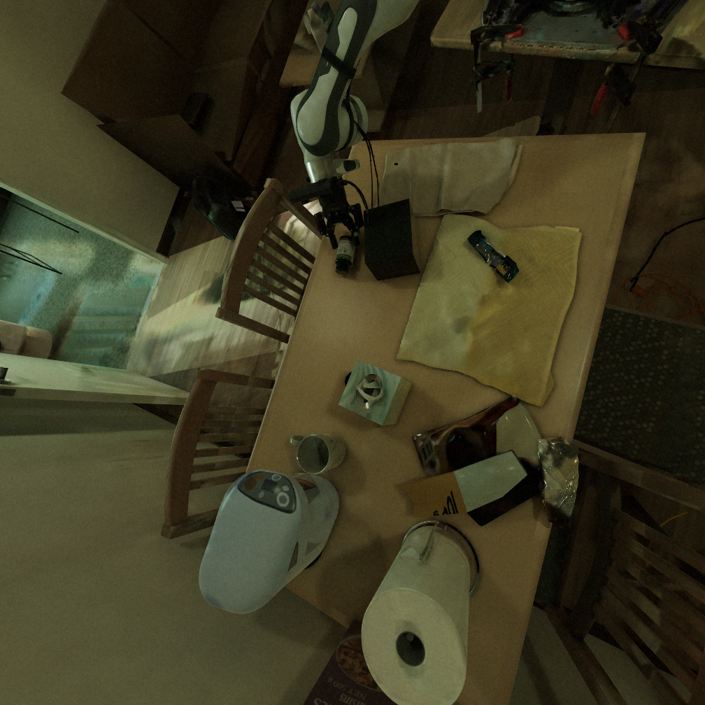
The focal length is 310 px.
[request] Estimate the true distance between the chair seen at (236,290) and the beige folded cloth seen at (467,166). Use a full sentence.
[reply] The straight-line distance between the chair seen at (236,290) and the beige folded cloth seen at (467,166) is 0.749 m.
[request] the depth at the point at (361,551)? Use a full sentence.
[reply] The z-distance from the camera to the point at (361,551) is 0.752 m.
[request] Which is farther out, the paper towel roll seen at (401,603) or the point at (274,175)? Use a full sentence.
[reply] When the paper towel roll seen at (401,603) and the point at (274,175) are compared by camera distance, the farther is the point at (274,175).
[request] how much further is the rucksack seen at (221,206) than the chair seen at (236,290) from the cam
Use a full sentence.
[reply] Relative to the camera, the rucksack seen at (221,206) is deeper than the chair seen at (236,290) by 0.984 m.
